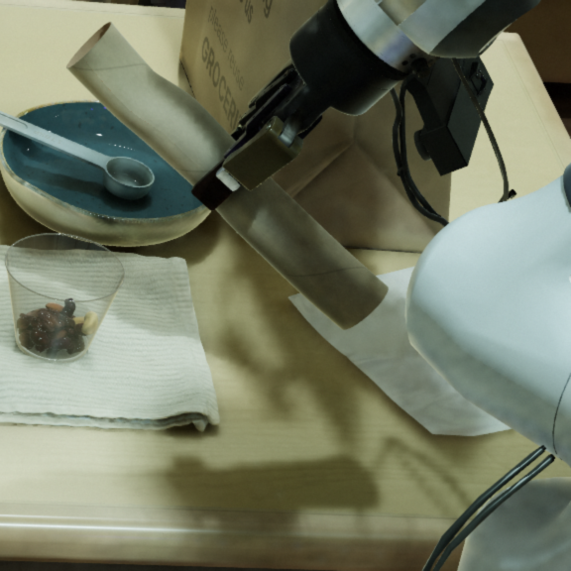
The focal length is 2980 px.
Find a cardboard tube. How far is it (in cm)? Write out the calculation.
Location: (144, 115)
Endpoints: (128, 127), (170, 82)
Span in the image = √((170 − 128)² + (127 − 82)²) = 62 px
True span ≈ 4.5 cm
Distance from the camera = focal length × true span ÷ span in the image = 2980 × 4.5 ÷ 62 = 216.3 cm
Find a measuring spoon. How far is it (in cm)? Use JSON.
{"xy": [133, 172], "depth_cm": 242.1}
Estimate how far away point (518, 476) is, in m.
2.187
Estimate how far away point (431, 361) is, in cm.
161.5
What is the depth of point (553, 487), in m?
1.646
